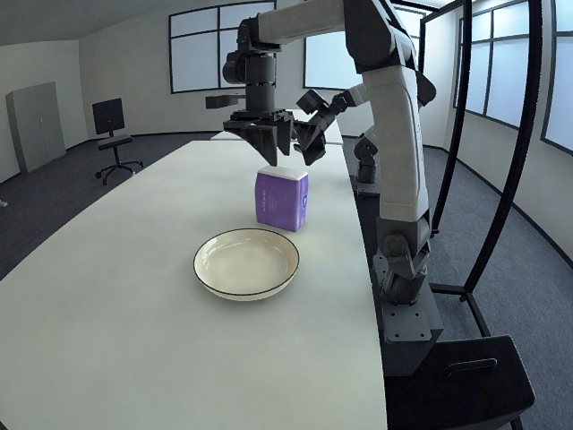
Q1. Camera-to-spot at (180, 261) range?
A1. approximately 0.476 meters

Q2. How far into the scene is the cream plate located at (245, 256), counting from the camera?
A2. approximately 0.483 meters

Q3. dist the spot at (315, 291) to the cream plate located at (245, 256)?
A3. approximately 0.147 meters

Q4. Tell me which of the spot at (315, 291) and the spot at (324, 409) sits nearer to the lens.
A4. the spot at (324, 409)

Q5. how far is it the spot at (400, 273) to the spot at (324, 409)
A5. approximately 0.205 meters

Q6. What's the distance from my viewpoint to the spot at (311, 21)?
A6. approximately 0.312 meters

